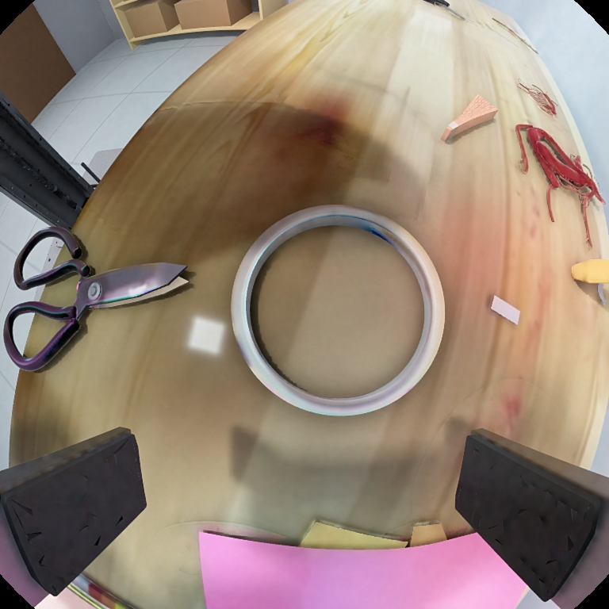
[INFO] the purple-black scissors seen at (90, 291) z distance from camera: 11.7cm
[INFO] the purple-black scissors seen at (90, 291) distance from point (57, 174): 64.3cm
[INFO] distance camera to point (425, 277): 11.6cm
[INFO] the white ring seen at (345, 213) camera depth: 12.1cm
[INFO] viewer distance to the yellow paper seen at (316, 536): 9.6cm
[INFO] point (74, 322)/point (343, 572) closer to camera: Point (343, 572)
